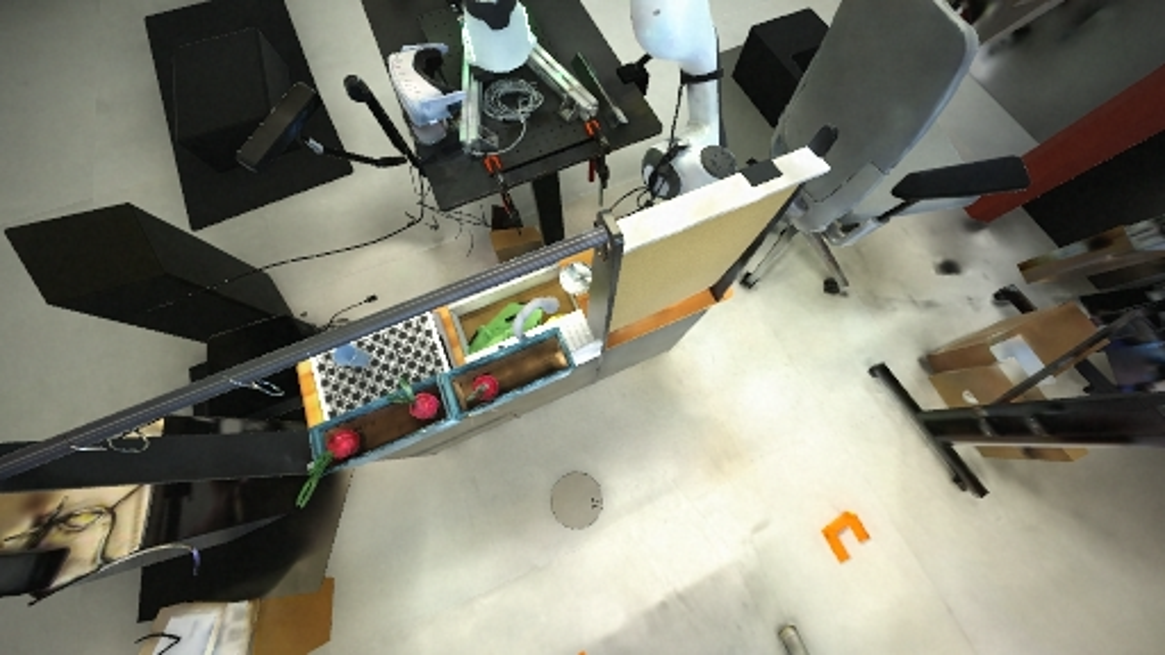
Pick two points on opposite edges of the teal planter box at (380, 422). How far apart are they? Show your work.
True size ≈ 11.2 cm
Edge pixels: (372, 403), (392, 452)
Size in the image = √((392 − 372)² + (452 − 403)²) = 53 px
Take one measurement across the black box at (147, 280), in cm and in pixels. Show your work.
True size ≈ 35.8 cm
Edge pixels: (136, 324), (162, 221)
Size in the image = √((162 − 136)² + (324 − 221)²) = 106 px
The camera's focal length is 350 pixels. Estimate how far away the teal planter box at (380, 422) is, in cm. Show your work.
Depth = focal length × true size / size in the image = 350 × 11.2 / 53 = 74.0 cm
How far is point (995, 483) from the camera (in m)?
1.318
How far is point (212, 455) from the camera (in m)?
0.551
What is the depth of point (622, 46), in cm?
202.3
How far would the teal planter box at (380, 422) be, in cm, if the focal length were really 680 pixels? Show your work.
Depth = focal length × true size / size in the image = 680 × 11.2 / 53 = 143.7 cm
